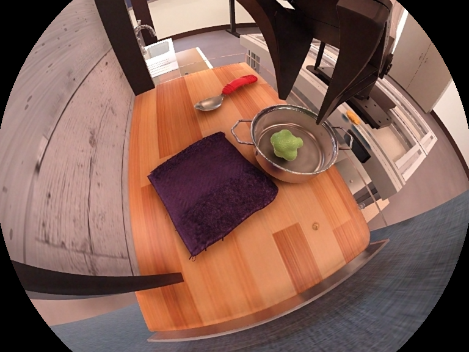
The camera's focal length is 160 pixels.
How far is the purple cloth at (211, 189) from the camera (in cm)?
16.0
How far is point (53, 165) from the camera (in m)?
0.06
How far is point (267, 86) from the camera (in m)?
0.25
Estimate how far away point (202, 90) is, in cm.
25.1
